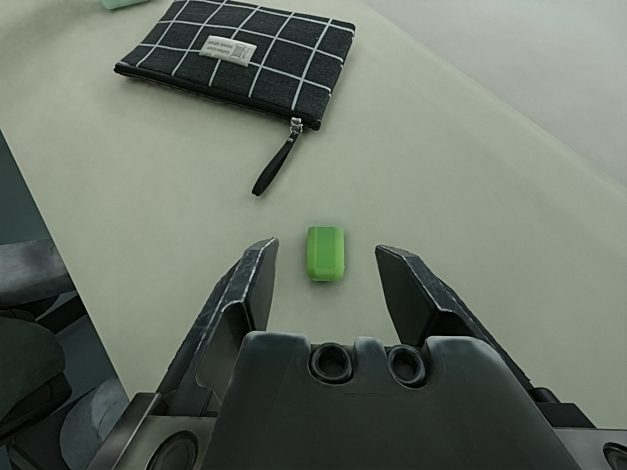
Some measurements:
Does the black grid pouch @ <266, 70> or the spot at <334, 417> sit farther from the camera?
It would be the black grid pouch @ <266, 70>.
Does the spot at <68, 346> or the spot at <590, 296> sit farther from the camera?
It would be the spot at <68, 346>.
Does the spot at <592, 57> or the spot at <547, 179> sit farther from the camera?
It would be the spot at <592, 57>.
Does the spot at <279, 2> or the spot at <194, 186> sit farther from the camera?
It would be the spot at <279, 2>.
